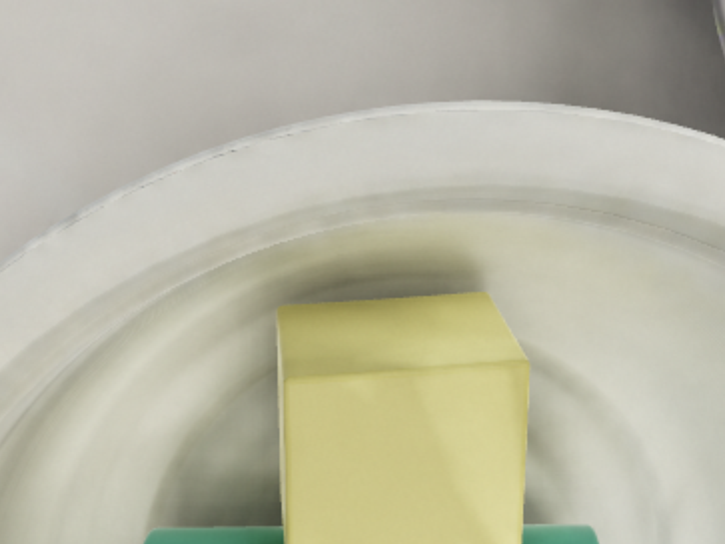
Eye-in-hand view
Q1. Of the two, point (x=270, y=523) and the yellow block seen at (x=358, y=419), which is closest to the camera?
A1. yellow block seen at (x=358, y=419)

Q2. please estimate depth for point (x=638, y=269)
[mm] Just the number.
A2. 177

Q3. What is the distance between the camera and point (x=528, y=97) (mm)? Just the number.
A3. 194

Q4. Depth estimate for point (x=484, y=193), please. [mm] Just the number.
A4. 138

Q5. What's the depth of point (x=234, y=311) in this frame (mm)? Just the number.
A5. 188

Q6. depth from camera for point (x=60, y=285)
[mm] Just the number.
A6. 133

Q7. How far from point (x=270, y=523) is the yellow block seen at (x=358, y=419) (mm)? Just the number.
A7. 43

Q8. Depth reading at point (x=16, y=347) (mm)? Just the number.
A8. 135

